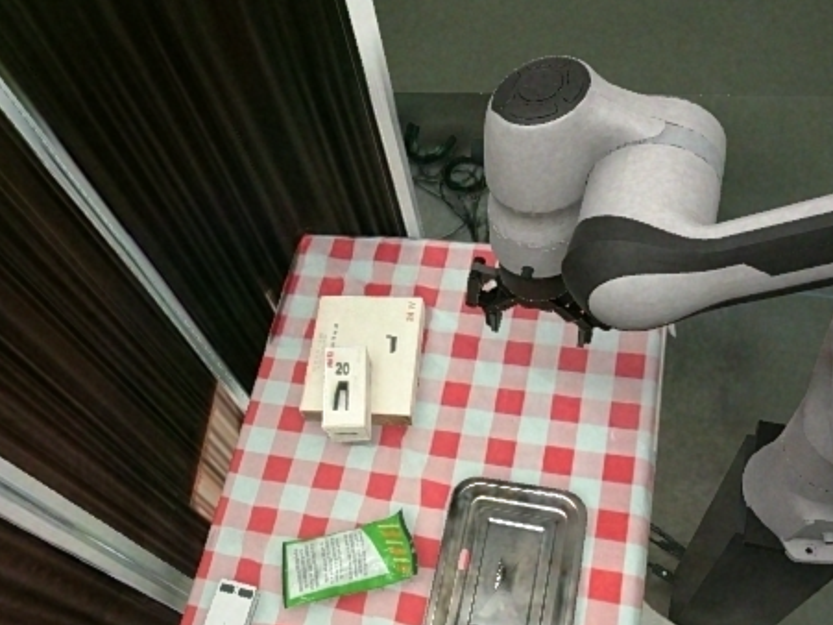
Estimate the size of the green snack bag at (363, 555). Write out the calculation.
Real span ≈ 18.6 cm
Edges: (282, 578), (413, 542)
Span in pixels = √((413 − 282)² + (578 − 542)²) = 136 px
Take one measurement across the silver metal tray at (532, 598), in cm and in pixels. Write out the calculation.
Real span ≈ 18.3 cm
Edges: (436, 565), (577, 593)
Span in pixels = √((577 − 436)² + (593 − 565)²) = 144 px
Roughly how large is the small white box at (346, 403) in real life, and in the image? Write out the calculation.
Real span ≈ 13.6 cm
Edges: (346, 346), (346, 441)
Span in pixels = 441 − 346 = 95 px
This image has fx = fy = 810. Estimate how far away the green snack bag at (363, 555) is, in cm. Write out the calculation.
Depth = focal length × real span ÷ span in pixels = 810 × 18.6 ÷ 136 = 110.8 cm
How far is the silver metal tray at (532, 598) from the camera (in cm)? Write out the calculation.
Depth = focal length × real span ÷ span in pixels = 810 × 18.3 ÷ 144 = 102.9 cm
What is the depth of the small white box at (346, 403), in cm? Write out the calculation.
Depth = focal length × real span ÷ span in pixels = 810 × 13.6 ÷ 95 = 116.0 cm
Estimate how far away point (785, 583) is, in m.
1.149
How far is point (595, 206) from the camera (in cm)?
57.5
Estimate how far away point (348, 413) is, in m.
1.112
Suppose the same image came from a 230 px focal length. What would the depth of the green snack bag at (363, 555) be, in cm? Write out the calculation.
Depth = focal length × real span ÷ span in pixels = 230 × 18.6 ÷ 136 = 31.5 cm
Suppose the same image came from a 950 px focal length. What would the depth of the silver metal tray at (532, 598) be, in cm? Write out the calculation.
Depth = focal length × real span ÷ span in pixels = 950 × 18.3 ÷ 144 = 120.7 cm
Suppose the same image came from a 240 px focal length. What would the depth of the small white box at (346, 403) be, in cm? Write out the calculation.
Depth = focal length × real span ÷ span in pixels = 240 × 13.6 ÷ 95 = 34.4 cm
